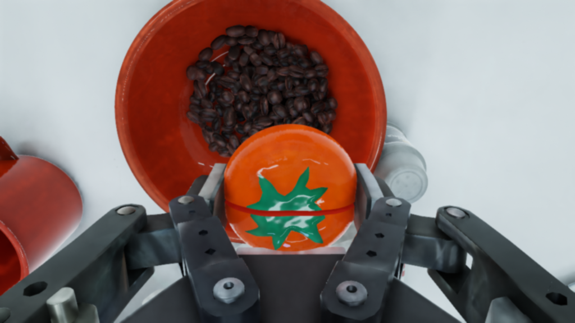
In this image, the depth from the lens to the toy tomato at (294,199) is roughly 14 cm.
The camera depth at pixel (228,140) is 28 cm.
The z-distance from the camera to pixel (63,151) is 29 cm.
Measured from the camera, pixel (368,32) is 26 cm away.
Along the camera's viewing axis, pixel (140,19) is 25 cm out.
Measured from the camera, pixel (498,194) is 30 cm away.
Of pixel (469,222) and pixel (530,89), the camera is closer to pixel (469,222).
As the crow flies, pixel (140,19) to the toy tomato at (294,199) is 19 cm.
